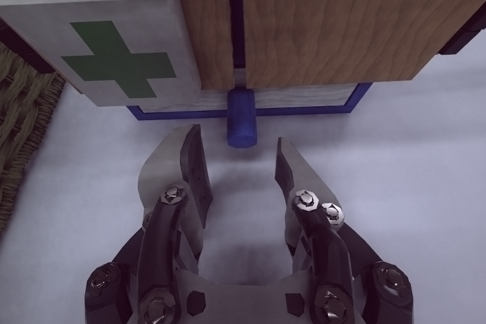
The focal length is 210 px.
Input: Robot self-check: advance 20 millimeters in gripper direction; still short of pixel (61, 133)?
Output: yes
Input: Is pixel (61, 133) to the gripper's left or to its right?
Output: left
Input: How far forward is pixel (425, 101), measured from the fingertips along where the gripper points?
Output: about 51 millimeters
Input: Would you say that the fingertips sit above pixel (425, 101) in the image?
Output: no
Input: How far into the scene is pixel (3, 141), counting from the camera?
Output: about 141 millimeters
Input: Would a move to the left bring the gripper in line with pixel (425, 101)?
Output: no
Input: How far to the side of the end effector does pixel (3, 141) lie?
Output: 157 millimeters to the left
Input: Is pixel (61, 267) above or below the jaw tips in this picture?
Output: below
